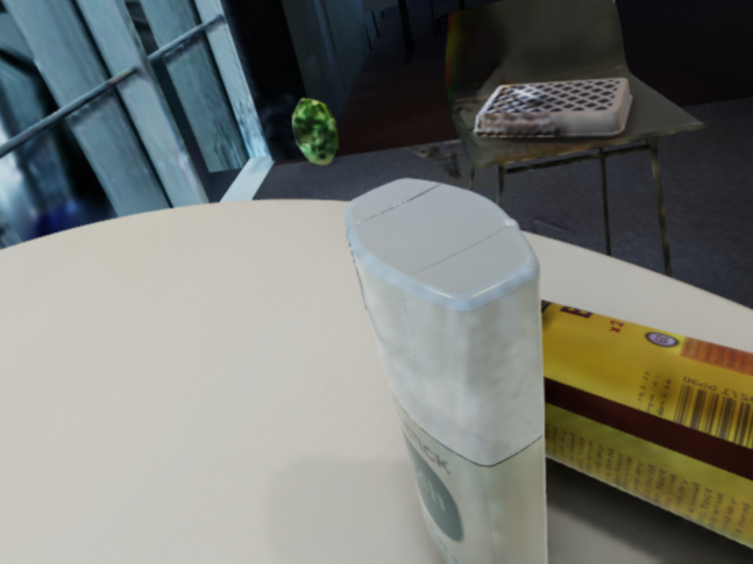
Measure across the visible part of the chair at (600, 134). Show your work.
True size ~ 43.0 cm
Endpoints: (470, 167), (689, 113)
Apparent size = sqrt((689 - 470)**2 + (167 - 113)**2) = 226 px
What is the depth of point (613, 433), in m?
0.136
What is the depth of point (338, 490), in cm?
18.2
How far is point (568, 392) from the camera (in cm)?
14.4
